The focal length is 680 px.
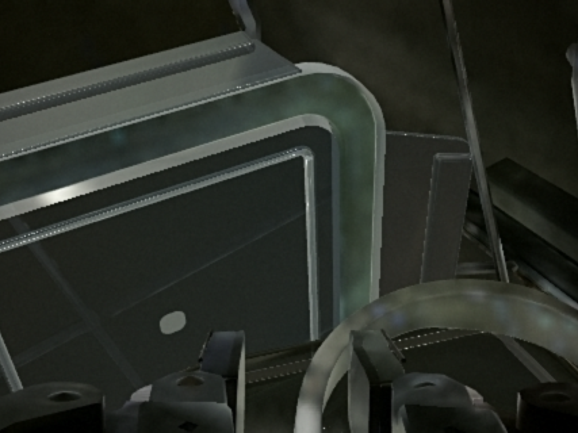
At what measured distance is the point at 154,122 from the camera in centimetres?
16.8

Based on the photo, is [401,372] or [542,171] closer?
[401,372]

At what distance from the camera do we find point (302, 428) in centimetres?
14.5

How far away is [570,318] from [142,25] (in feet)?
1.913

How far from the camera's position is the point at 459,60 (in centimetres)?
18.5

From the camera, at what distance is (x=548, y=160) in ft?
0.837

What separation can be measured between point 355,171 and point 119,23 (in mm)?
530

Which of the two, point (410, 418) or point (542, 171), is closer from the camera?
point (410, 418)

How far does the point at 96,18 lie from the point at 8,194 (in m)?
0.548

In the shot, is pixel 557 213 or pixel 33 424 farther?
pixel 557 213

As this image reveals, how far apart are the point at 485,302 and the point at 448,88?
0.464 feet

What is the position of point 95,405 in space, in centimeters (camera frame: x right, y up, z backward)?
(-2.9, -2.8, -10.0)

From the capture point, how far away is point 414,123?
36.7 centimetres

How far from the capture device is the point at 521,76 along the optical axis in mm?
244

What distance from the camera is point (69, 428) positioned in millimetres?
96

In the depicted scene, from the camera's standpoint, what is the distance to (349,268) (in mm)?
227

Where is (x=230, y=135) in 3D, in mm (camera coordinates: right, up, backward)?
(-15, 21, -180)
